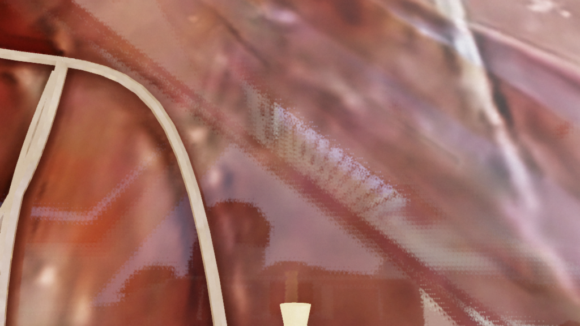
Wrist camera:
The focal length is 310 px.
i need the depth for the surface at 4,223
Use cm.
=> 13.7 cm
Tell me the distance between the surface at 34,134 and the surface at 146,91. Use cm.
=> 5.6 cm
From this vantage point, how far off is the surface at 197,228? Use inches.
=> 5.4 in
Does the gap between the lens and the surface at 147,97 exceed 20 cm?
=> no
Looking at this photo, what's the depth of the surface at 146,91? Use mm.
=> 156 mm
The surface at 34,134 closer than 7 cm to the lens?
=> no
